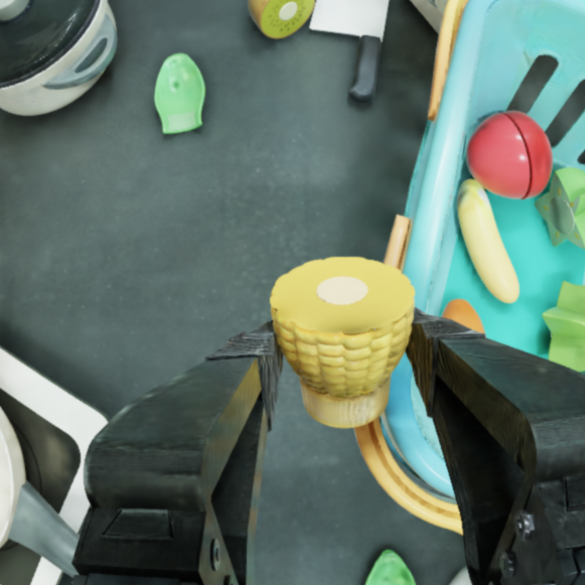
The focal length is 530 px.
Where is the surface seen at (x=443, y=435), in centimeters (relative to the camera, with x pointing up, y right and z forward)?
(-3.4, 3.6, 11.9)

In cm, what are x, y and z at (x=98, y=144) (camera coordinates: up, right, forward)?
(10.1, -13.1, 33.3)

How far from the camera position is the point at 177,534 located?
0.070 metres

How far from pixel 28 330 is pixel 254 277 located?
0.152 meters

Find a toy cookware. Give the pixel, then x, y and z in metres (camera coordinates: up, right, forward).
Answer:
[24,27], at (0.167, -0.166, 0.273)

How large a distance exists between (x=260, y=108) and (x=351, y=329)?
0.251 meters

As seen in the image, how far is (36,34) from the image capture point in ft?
0.896

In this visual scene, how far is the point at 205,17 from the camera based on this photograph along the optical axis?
348mm

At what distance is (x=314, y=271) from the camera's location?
148 mm

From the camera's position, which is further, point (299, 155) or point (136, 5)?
point (136, 5)

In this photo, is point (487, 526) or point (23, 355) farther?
point (23, 355)

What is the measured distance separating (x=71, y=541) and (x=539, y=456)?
9.44 inches

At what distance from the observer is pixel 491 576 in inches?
3.45

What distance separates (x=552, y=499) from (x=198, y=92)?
0.325 m

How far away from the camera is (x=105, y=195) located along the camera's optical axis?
12.88 inches

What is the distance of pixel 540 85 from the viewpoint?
0.337 meters

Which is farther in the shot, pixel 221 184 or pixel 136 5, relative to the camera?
pixel 136 5

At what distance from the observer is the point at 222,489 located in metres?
0.110
